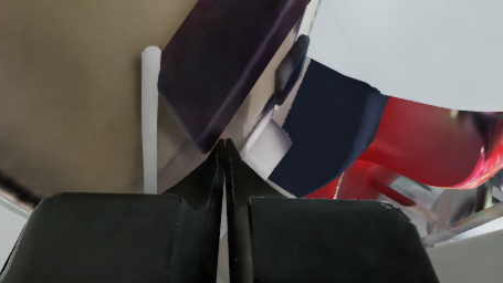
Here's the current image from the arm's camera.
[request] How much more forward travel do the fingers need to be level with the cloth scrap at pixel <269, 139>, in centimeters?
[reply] 5.3 cm
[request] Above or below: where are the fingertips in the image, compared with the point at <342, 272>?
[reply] above
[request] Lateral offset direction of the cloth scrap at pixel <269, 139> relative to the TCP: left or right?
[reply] right
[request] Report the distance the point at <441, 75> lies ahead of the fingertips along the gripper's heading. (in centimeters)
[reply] 5.7 cm
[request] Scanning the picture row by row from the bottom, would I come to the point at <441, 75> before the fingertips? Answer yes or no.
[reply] no
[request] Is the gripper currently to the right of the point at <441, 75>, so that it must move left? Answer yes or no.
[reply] no
